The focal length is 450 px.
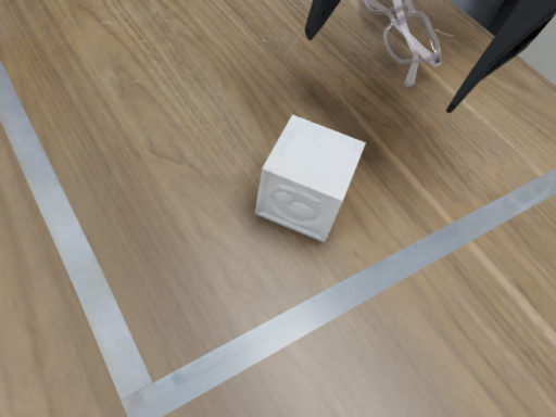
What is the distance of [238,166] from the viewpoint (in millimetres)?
343

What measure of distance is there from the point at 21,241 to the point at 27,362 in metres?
0.078

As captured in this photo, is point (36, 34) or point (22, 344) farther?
point (36, 34)

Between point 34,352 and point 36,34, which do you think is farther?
point 36,34

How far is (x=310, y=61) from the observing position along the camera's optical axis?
0.424m

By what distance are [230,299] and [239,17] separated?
29.4 cm

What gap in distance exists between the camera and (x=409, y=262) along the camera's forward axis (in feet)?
1.035

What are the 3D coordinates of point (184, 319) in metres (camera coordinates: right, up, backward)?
(-0.056, -0.067, -0.272)

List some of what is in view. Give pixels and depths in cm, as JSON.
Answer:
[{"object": "white block", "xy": [289, 181], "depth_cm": 27.8}, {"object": "clear glasses", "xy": [400, 38], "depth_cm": 42.3}]

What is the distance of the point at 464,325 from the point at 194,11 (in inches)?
14.44

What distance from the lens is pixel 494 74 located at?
0.451 m

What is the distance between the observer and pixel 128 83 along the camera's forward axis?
377 millimetres

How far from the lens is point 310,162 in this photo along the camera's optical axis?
28.6cm

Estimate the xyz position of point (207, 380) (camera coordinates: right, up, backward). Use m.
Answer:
(-0.039, -0.096, -0.254)

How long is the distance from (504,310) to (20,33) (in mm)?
443

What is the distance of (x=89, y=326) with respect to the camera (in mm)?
262

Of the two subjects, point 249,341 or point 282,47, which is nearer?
point 249,341

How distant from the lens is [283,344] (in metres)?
0.271
